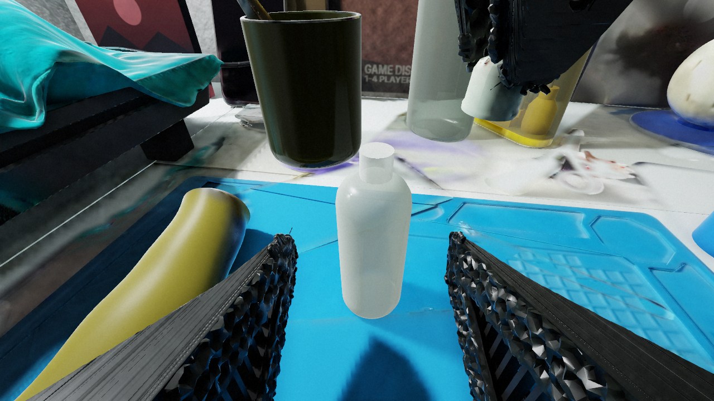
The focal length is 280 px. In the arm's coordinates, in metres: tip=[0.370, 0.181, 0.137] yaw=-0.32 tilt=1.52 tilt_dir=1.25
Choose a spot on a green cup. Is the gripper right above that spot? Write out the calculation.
Green cup: at (297, 47)
Where the gripper would land: (368, 306)
Offset right in the image ≈ -0.040 m
Offset up in the image ≈ 0.118 m
Image right, in the arm's axes = (cos(yaw), sin(yaw)) = (cos(-0.32), sin(-0.32)) = (0.949, -0.315)
Image up, in the arm's axes = (-sin(yaw), cos(yaw)) = (0.315, 0.949)
Move = offset right × image right + offset up × image up = -0.040 × (0.949, -0.315) + 0.118 × (0.315, 0.949) = (-0.001, 0.125) m
New position = tip + move = (0.370, 0.181) + (-0.001, 0.125) = (0.369, 0.306) m
Distance to move = √((-0.001)² + 0.125²) = 0.125 m
Lined up (within 0.02 m)? 0.125 ≥ 0.02, so no
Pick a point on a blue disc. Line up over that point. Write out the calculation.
Blue disc: at (663, 130)
Where the gripper would land: (368, 306)
Offset right in the image ≈ 0.291 m
Offset up in the image ≈ 0.184 m
Image right, in the arm's axes = (cos(yaw), sin(yaw)) = (cos(-0.32), sin(-0.32)) = (0.949, -0.315)
Image up, in the arm's axes = (-sin(yaw), cos(yaw)) = (0.315, 0.949)
Move = offset right × image right + offset up × image up = 0.291 × (0.949, -0.315) + 0.184 × (0.315, 0.949) = (0.334, 0.083) m
New position = tip + move = (0.370, 0.181) + (0.334, 0.083) = (0.704, 0.264) m
Distance to move = √(0.334² + 0.083²) = 0.344 m
Already lined up (within 0.02 m)? 0.344 ≥ 0.02, so no
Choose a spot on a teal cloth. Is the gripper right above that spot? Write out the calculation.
Teal cloth: at (37, 61)
Where the gripper would land: (368, 306)
Offset right in the image ≈ -0.150 m
Offset up in the image ≈ 0.069 m
Image right, in the arm's axes = (cos(yaw), sin(yaw)) = (cos(-0.32), sin(-0.32)) = (0.949, -0.315)
Image up, in the arm's axes = (-sin(yaw), cos(yaw)) = (0.315, 0.949)
Move = offset right × image right + offset up × image up = -0.150 × (0.949, -0.315) + 0.069 × (0.315, 0.949) = (-0.121, 0.113) m
New position = tip + move = (0.370, 0.181) + (-0.121, 0.113) = (0.249, 0.294) m
Distance to move = √((-0.121)² + 0.113²) = 0.166 m
Lined up (within 0.02 m)? 0.166 ≥ 0.02, so no
